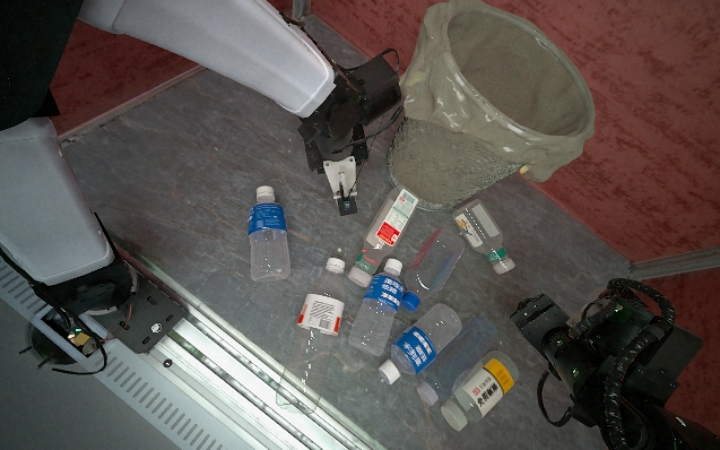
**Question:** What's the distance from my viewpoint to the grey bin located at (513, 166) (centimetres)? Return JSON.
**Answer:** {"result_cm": 43.3}

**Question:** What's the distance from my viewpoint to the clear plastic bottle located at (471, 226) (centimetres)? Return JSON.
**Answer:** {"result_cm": 57.8}

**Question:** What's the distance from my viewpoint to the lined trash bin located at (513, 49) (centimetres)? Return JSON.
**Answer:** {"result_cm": 48.8}

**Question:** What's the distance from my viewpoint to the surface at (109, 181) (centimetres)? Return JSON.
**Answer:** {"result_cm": 45.2}

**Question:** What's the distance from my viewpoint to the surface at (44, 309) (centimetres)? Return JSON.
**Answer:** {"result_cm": 37.2}

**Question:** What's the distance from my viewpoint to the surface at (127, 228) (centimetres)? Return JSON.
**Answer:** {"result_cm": 43.4}

